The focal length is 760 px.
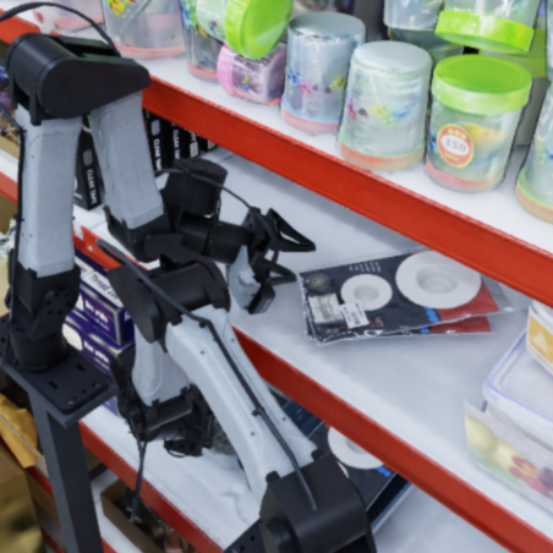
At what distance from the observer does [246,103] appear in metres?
0.868

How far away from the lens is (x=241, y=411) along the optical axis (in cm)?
70.7

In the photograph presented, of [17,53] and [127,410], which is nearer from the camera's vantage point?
[17,53]

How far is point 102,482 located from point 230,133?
1.039 metres

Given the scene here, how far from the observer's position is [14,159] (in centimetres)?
138.1

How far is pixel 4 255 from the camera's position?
54.19 inches

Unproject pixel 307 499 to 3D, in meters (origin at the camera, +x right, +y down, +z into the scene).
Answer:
(0.026, 0.188, 0.656)

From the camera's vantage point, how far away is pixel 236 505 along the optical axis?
1202 millimetres

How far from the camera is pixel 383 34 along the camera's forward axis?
0.996 metres

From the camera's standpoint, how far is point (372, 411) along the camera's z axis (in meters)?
0.940

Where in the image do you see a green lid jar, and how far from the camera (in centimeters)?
[488, 115], 66.4 centimeters

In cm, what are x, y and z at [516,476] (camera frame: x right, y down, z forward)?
(25.4, 21.1, 83.5)

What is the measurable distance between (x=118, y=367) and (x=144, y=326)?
31.3 cm

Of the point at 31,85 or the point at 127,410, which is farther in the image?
the point at 127,410

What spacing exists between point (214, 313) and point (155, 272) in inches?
5.55

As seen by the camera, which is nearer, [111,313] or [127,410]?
[127,410]

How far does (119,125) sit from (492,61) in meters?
0.394

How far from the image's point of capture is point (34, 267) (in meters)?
0.856
